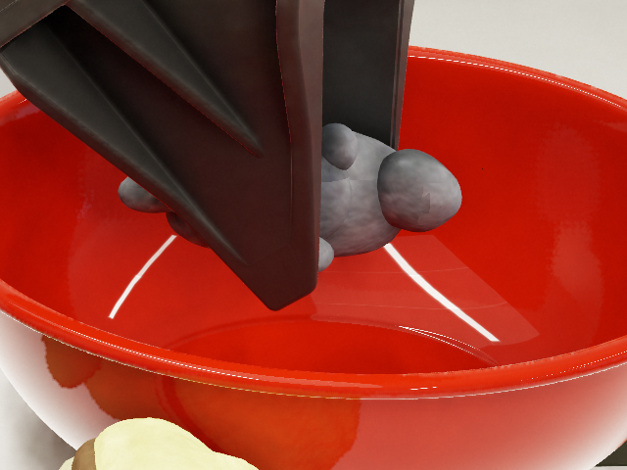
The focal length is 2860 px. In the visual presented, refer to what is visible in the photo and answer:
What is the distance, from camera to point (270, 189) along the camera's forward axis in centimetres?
53.9

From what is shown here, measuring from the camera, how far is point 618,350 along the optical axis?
49.1 cm

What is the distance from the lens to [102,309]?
589 mm

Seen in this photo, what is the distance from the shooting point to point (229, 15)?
521mm

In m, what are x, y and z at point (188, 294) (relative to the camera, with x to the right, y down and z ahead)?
(-0.026, 0.013, 0.603)

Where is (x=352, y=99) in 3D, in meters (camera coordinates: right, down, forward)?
(0.008, -0.027, 0.571)

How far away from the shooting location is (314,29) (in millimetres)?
516

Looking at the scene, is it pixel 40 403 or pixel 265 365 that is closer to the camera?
pixel 40 403

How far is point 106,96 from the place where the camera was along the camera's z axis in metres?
0.542

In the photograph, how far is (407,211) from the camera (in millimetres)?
558

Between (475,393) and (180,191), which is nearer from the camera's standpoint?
(475,393)

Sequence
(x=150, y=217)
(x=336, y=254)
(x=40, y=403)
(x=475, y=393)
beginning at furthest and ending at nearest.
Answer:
1. (x=150, y=217)
2. (x=336, y=254)
3. (x=40, y=403)
4. (x=475, y=393)

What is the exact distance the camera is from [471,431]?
0.490m

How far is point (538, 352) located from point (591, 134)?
0.047 meters

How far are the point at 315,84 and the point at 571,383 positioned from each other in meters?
0.075

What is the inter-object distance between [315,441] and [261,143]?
0.071 metres

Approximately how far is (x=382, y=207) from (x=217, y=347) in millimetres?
54

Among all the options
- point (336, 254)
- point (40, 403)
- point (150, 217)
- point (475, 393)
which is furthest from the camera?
point (150, 217)

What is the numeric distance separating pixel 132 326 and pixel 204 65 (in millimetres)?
81

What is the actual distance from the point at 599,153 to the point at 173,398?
14.2 cm

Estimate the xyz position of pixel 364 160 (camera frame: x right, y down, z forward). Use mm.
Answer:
(10, -15, 560)

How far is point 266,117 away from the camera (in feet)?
1.740

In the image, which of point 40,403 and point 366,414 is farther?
point 40,403
